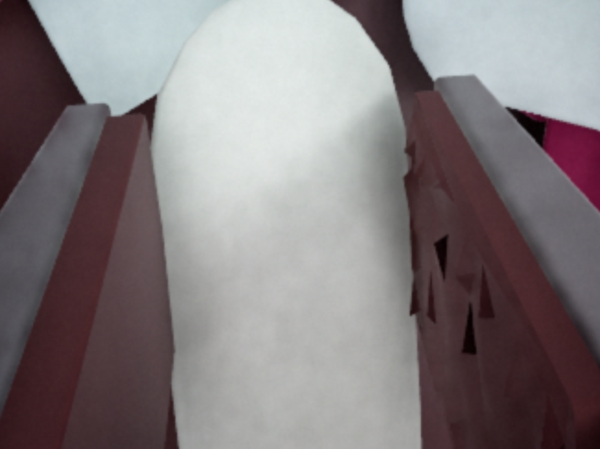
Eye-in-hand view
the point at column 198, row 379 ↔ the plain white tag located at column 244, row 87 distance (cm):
2.6
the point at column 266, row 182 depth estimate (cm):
8.1
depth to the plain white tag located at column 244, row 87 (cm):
8.0
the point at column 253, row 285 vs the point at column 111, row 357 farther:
point at column 253, row 285
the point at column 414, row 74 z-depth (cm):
13.1
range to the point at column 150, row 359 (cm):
6.8
